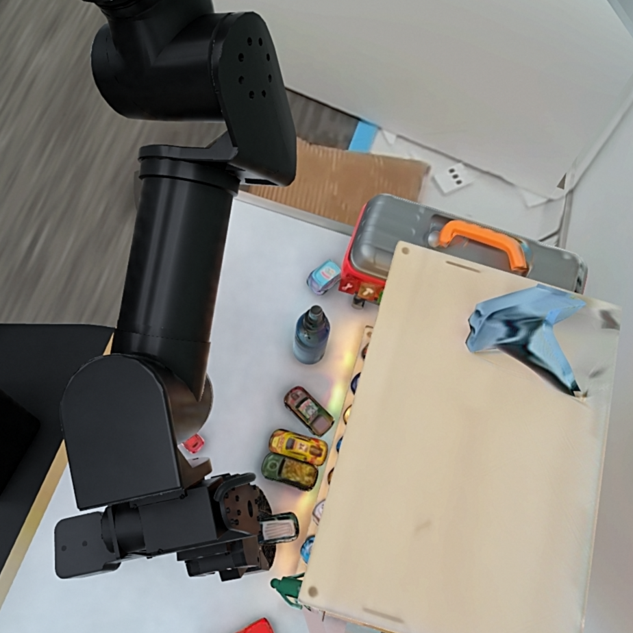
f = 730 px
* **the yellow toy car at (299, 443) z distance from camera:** 848 mm
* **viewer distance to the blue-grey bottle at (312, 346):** 838 mm
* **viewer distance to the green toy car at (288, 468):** 836 mm
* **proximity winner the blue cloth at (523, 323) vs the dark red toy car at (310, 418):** the blue cloth
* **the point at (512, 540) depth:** 603 mm
